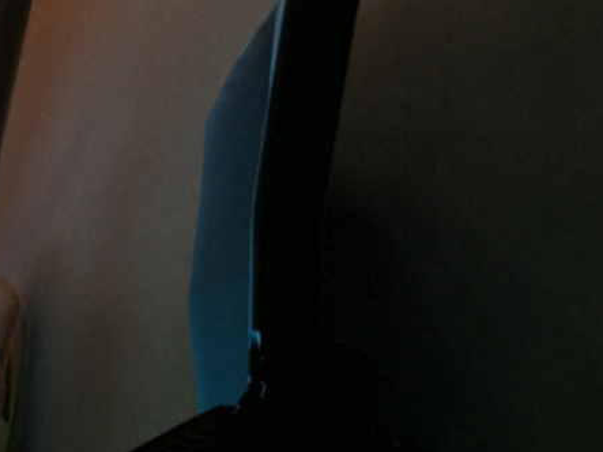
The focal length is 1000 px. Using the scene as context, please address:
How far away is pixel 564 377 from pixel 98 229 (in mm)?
319

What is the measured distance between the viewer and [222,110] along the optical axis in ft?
0.95

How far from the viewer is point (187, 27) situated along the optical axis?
41.0cm

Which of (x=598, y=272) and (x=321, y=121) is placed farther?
(x=598, y=272)

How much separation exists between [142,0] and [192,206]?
5.69 inches

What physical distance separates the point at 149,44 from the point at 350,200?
8.34 inches

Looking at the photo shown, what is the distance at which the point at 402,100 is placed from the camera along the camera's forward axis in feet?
0.84

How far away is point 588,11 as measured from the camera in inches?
7.92

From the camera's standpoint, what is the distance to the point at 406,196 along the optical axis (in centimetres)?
24.8

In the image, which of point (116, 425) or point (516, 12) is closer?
point (516, 12)

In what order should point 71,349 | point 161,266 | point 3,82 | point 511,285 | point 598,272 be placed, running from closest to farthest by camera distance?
point 598,272, point 511,285, point 161,266, point 71,349, point 3,82

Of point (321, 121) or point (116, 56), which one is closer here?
point (321, 121)

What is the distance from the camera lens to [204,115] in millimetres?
377

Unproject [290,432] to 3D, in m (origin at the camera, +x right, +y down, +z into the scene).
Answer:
(-0.002, 0.029, 0.139)

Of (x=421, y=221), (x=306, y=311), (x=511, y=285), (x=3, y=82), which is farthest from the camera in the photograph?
(x=3, y=82)

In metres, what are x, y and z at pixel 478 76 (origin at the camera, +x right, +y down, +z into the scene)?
(0.040, -0.034, 0.230)

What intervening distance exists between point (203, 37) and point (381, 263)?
6.78 inches

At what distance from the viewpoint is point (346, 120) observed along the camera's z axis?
0.28 m

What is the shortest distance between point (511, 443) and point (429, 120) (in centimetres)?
8.3

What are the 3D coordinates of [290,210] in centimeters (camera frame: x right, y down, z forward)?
(-0.2, -0.2, 14.9)

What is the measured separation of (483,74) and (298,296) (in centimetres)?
10.5

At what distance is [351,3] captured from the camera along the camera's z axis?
158 mm

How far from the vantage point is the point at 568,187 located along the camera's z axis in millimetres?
198
